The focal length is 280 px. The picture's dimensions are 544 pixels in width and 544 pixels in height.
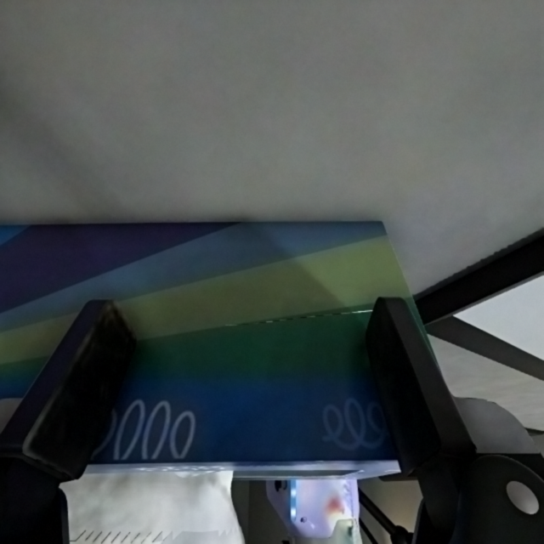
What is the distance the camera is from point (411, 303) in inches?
3.95

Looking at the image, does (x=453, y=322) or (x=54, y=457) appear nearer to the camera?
(x=54, y=457)

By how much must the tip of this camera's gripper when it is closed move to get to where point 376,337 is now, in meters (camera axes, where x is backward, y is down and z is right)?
(0.012, 0.009, 0.036)

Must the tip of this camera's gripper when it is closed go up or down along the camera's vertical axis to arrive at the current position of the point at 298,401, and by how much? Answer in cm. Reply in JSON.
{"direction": "down", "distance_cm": 2.8}

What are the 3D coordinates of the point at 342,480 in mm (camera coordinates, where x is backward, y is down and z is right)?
(-470, 352, 118)

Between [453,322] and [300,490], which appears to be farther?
[300,490]

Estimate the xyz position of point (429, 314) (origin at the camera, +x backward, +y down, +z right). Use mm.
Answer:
(-171, 26, 97)

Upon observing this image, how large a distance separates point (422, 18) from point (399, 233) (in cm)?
8.1

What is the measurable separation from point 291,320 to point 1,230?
0.439 feet

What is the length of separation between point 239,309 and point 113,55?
0.08m

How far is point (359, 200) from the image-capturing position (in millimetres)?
119

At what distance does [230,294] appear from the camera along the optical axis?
102mm

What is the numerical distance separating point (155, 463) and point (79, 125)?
0.348 ft

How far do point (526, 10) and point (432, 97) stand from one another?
1.00 inches

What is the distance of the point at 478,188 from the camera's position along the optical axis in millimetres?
115

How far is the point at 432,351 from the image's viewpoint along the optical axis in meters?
0.09

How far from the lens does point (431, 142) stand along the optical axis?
0.326ft

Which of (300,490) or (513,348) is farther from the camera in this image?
(300,490)

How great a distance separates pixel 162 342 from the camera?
9.0 cm

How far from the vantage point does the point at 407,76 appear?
8.4 centimetres

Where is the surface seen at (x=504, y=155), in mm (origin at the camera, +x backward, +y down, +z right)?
(-104, -43, 87)

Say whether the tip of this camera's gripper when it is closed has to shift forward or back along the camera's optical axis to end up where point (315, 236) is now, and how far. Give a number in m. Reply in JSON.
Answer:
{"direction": "forward", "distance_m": 0.030}

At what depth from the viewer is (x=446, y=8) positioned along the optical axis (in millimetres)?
72

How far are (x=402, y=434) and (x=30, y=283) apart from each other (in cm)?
13.2

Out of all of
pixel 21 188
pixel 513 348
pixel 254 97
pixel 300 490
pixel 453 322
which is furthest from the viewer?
pixel 300 490

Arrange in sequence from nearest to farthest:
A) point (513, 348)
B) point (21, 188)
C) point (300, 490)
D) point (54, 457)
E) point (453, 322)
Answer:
point (54, 457) → point (21, 188) → point (453, 322) → point (513, 348) → point (300, 490)

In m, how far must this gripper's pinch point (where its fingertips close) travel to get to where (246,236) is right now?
0.04
